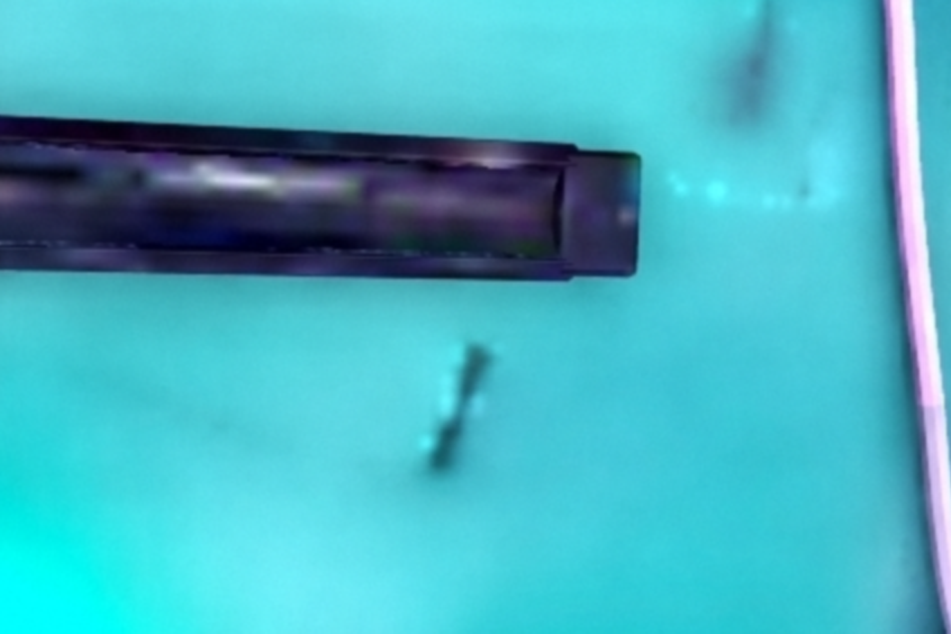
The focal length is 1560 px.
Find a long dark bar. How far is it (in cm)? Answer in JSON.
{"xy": [578, 210], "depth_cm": 25.0}
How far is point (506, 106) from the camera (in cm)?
25.5
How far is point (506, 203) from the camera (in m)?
0.250
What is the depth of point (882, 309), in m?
0.278
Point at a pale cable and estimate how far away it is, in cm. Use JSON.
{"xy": [925, 345], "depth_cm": 27.5}
